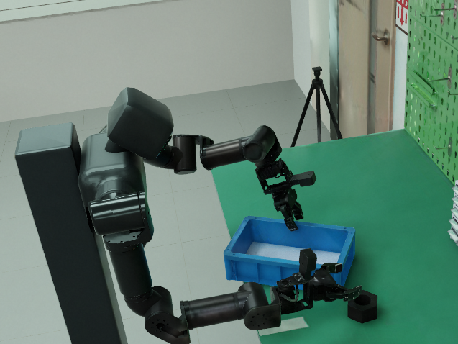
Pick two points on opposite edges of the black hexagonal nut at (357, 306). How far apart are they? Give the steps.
Physical span ≈ 8.7 cm
Edges: (347, 306), (377, 306)
Apparent span = 377 - 347 = 30 px
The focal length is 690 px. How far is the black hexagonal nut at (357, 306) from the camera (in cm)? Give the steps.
Distance = focal length * physical span / apparent span = 690 * 8.7 / 30 = 200.1 cm
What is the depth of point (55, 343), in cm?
333.7
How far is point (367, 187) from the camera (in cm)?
265.4
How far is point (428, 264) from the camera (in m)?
2.22
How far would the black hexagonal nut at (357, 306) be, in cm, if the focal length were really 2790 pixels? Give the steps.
Distance = focal length * physical span / apparent span = 2790 * 8.7 / 30 = 809.1 cm
